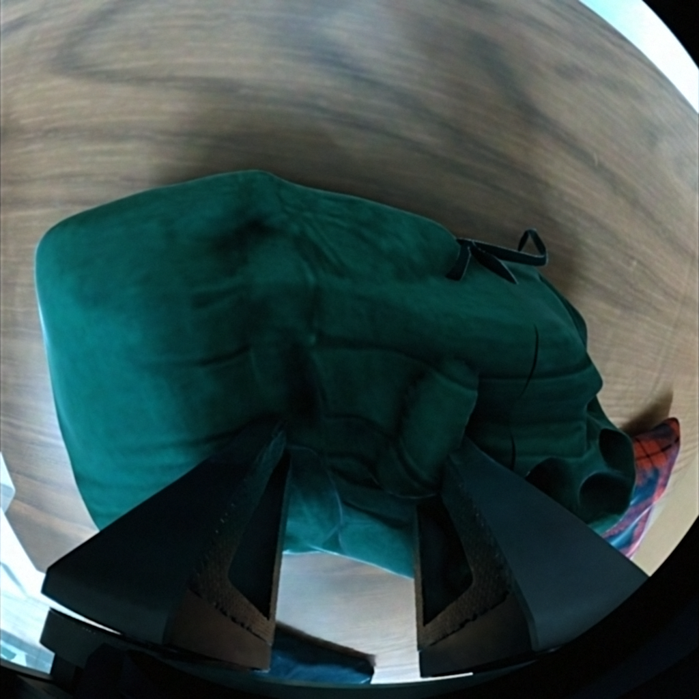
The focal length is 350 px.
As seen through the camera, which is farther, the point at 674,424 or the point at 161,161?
the point at 674,424

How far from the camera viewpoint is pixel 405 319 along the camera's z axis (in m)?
0.07

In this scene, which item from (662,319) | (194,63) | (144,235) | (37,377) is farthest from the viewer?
(662,319)

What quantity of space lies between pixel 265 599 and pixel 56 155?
0.17 meters

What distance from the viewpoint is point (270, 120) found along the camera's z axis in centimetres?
9.8

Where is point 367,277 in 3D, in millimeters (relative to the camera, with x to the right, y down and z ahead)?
(4, -15, 71)

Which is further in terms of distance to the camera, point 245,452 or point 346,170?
point 346,170

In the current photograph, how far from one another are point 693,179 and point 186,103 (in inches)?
11.31

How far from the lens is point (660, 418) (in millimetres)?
195

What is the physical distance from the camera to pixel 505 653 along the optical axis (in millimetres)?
28

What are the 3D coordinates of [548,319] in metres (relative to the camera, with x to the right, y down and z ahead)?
(0.043, -0.007, 0.066)

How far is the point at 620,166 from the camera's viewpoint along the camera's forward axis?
120 mm

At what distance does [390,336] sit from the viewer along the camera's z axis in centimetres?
7.1

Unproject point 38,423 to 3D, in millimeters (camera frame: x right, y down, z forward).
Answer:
(-154, 37, 121)

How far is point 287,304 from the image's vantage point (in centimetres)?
6.8

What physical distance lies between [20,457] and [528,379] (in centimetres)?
23.4

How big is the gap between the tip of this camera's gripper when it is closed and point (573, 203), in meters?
0.13

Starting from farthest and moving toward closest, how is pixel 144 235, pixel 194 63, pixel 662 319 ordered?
pixel 662 319 → pixel 194 63 → pixel 144 235

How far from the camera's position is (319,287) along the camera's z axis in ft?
0.23

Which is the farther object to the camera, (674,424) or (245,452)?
(674,424)

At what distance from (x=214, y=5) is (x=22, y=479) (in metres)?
0.25

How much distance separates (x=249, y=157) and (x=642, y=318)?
0.717 feet

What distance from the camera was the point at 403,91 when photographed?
100 mm

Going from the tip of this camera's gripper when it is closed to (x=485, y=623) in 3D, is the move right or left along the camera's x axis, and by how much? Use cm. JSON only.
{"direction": "right", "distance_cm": 1.8}

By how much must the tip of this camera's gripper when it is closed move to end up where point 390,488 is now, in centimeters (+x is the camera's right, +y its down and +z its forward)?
(0.8, 1.2, -3.2)

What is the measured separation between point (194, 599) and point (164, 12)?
0.17 m

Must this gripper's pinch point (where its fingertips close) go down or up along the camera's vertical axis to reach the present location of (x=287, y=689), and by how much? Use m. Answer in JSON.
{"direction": "down", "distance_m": 0.016}
